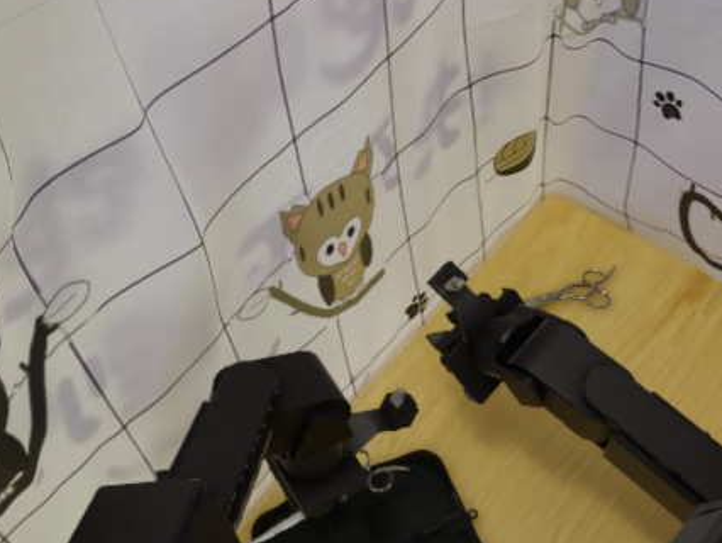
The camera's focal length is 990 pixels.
The actual distance between the silver scissors at 544,297 and pixel 480,340 is close to 9.6 in.
The 3D distance between pixel 400,520 and pixel 341,540 comes to 2.5 in.
From pixel 400,411 to pixel 285,413 it is 6.2 in.
In camera coordinates, the silver scissors at 544,297 has a depth of 45.4 in.
Along the camera's viewing axis, pixel 500,341 is 35.3 in out.
The distance separating pixel 500,341 and pixel 607,423 is roughly 4.9 in.
Between pixel 400,520 and pixel 285,413, the one closer to the camera is pixel 285,413.
